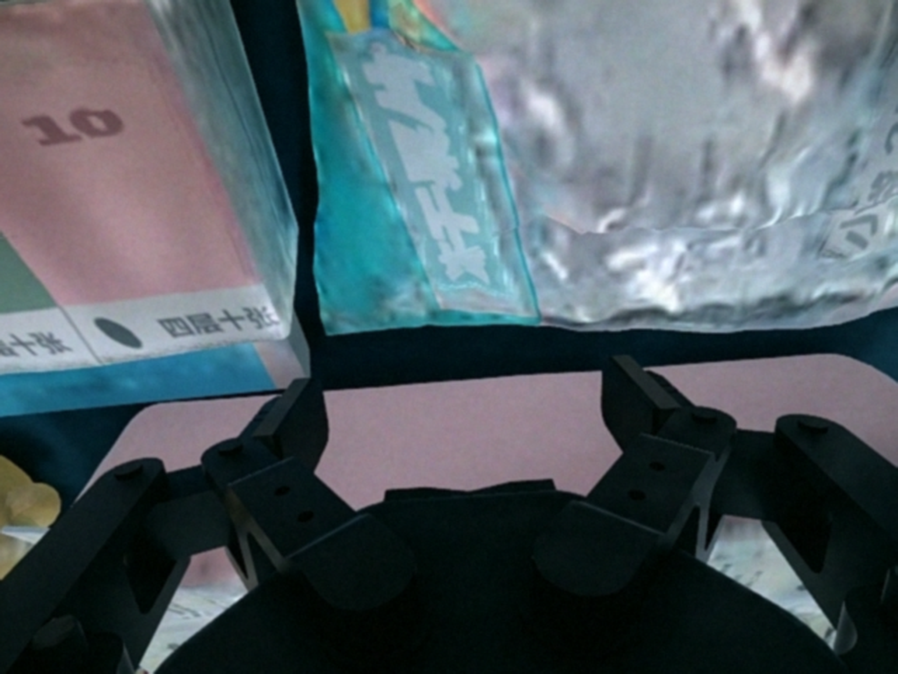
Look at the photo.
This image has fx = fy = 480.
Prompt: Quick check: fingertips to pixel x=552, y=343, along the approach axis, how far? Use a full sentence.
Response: To be level with pixel x=552, y=343, the gripper must still advance 41 mm.

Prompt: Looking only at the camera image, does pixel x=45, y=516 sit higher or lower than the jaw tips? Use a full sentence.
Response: Pixel x=45, y=516 is lower in the camera image.

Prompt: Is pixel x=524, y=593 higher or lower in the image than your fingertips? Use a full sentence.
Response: In the image, pixel x=524, y=593 appears lower than the fingertips.

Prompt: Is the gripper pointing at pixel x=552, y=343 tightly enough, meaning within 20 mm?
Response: No

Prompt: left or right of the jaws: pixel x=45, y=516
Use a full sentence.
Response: To bring the tool in line with pixel x=45, y=516, nudge it left.

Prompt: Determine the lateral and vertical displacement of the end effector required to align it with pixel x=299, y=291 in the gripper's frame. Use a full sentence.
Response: The sideways and vertical offset from the gripper's axis to pixel x=299, y=291 is 58 mm left and 25 mm up.

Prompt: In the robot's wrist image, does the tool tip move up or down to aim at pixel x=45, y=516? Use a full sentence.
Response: To point right at pixel x=45, y=516, the image-frame shift for the gripper is down.

